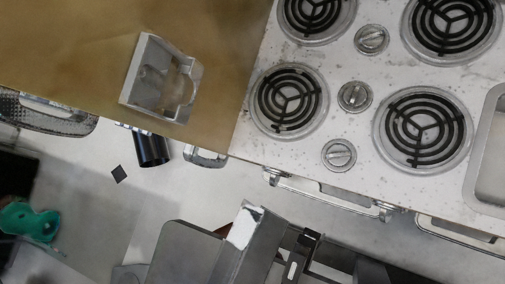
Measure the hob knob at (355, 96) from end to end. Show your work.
True size ~ 3.6 cm
Opposite edges: (349, 86), (360, 106)
Size in the image = sqrt((360 - 349)**2 + (106 - 86)**2) = 23 px
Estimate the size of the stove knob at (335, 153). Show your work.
True size ~ 3.6 cm
Opposite edges: (328, 148), (348, 163)
Size in the image = sqrt((348 - 328)**2 + (163 - 148)**2) = 25 px
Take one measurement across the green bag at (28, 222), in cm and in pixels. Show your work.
True size ~ 11.0 cm
Opposite edges: (25, 237), (32, 208)
Size in the image = sqrt((32 - 25)**2 + (237 - 208)**2) = 30 px
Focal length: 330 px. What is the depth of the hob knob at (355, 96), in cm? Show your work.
Distance from the camera = focal length * true size / size in the image = 330 * 3.6 / 23 = 51.7 cm
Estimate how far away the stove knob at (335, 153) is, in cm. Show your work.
Distance from the camera = focal length * true size / size in the image = 330 * 3.6 / 25 = 47.5 cm
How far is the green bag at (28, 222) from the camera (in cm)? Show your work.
Distance from the camera = focal length * true size / size in the image = 330 * 11.0 / 30 = 121.0 cm
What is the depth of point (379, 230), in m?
0.988
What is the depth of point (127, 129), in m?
1.300
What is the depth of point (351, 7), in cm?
52.7
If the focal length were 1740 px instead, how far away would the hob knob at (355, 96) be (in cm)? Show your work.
Distance from the camera = focal length * true size / size in the image = 1740 * 3.6 / 23 = 272.3 cm
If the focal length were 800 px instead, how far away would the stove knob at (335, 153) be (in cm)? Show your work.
Distance from the camera = focal length * true size / size in the image = 800 * 3.6 / 25 = 115.2 cm
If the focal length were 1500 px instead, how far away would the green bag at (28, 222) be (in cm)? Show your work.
Distance from the camera = focal length * true size / size in the image = 1500 * 11.0 / 30 = 550.0 cm
